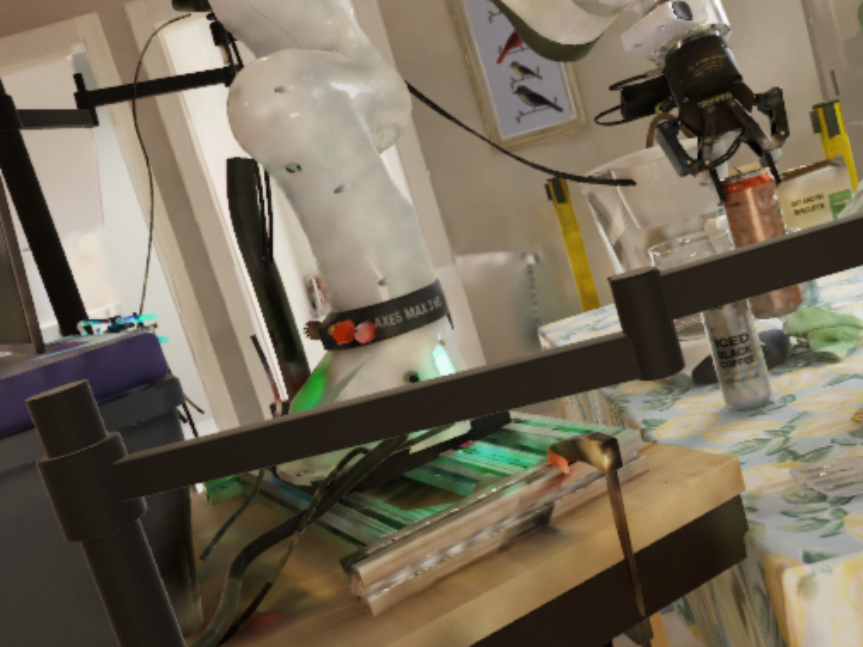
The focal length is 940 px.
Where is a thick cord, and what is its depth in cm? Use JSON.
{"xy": [287, 531], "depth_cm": 82.1}
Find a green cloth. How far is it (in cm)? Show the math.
Position in the image: (826, 338)
Edge pixels: (784, 321), (861, 340)
Size in the image = √((861 − 784)² + (340 − 321)²) = 79 px
Physical size ≈ 9.7 cm
Distance from the camera = focal length × physical size / size in the image = 940 × 9.7 / 79 = 115.4 cm
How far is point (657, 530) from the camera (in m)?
0.740
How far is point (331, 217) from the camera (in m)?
0.885
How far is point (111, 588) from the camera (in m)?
0.543
